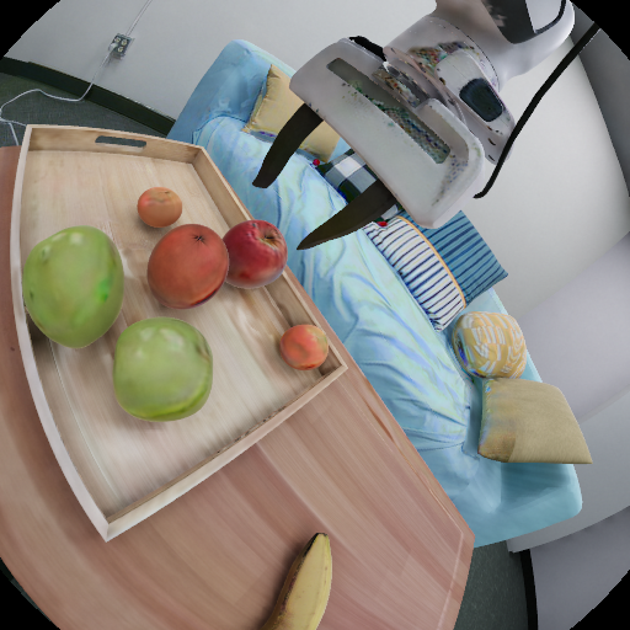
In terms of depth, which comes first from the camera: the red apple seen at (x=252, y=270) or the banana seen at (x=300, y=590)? banana
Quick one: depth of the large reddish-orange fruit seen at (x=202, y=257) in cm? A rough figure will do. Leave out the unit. 20
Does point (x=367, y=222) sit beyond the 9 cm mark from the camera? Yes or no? yes
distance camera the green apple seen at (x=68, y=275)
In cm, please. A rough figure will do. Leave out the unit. 11
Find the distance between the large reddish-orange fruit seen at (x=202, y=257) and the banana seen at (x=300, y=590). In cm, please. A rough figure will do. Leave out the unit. 27
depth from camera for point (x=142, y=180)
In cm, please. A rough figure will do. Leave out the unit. 29
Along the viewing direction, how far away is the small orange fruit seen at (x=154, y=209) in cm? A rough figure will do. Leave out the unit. 24
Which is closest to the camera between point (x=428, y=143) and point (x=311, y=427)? point (x=428, y=143)
